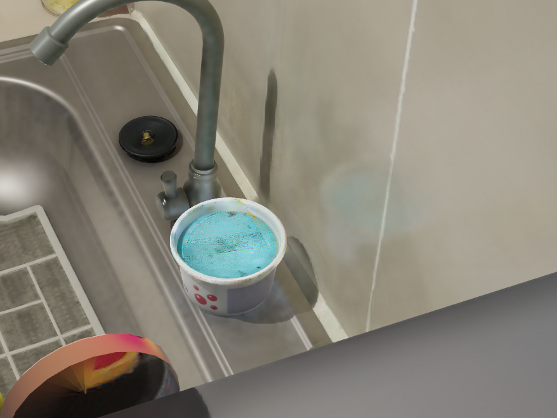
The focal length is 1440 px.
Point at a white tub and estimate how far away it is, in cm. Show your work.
Position in the image: (226, 254)
Edges: (213, 199), (252, 309)
Size in the image = √((252 - 213)² + (309 - 199)²) = 117 px
Actual size ≈ 10.2 cm
Depth = focal length × actual size / size in the image = 1440 × 10.2 / 117 = 125.5 cm
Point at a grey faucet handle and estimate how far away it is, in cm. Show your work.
Position in the image: (169, 205)
Edges: (156, 200), (183, 190)
Size in the image = √((183 - 156)² + (200 - 190)²) = 29 px
Actual size ≈ 2.6 cm
Depth = focal length × actual size / size in the image = 1440 × 2.6 / 29 = 129.1 cm
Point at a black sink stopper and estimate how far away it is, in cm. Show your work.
Position in the image: (149, 130)
Edges: (118, 137), (178, 137)
Size in the image = 178 - 118 = 60 px
Actual size ≈ 5.7 cm
Depth = focal length × actual size / size in the image = 1440 × 5.7 / 60 = 136.8 cm
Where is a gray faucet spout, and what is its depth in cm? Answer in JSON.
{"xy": [67, 26], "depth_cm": 110.0}
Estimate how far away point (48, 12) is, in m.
1.552
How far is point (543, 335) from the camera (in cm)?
57.4
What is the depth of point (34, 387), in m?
0.511
